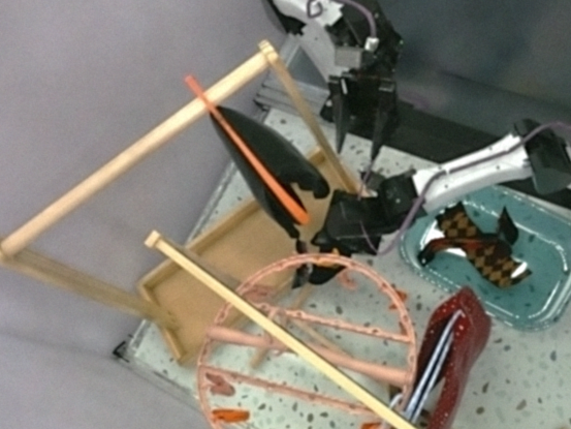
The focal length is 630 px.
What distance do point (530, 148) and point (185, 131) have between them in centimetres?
78.6

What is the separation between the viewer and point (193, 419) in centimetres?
130.4

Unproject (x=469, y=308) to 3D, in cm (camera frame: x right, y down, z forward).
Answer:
(29.3, 14.9, 98.7)

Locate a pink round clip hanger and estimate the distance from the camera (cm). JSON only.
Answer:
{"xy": [213, 332], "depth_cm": 100.6}

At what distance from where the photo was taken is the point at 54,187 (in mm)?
1195

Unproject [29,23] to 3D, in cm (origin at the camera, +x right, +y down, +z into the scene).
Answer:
(-40.9, -30.7, 102.8)

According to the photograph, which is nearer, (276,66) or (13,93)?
(276,66)

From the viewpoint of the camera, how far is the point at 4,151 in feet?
3.530

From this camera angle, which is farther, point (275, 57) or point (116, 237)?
point (116, 237)

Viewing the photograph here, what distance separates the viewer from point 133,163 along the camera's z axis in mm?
1000

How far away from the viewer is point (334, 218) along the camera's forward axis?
1.068 m

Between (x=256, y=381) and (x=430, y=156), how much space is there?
73.8 centimetres

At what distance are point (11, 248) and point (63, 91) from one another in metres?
0.300

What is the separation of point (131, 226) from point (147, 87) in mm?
318

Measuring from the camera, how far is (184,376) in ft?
4.786

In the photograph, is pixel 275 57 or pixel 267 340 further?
pixel 275 57

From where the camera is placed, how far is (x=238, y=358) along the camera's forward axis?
1.434m

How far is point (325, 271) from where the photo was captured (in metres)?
1.275
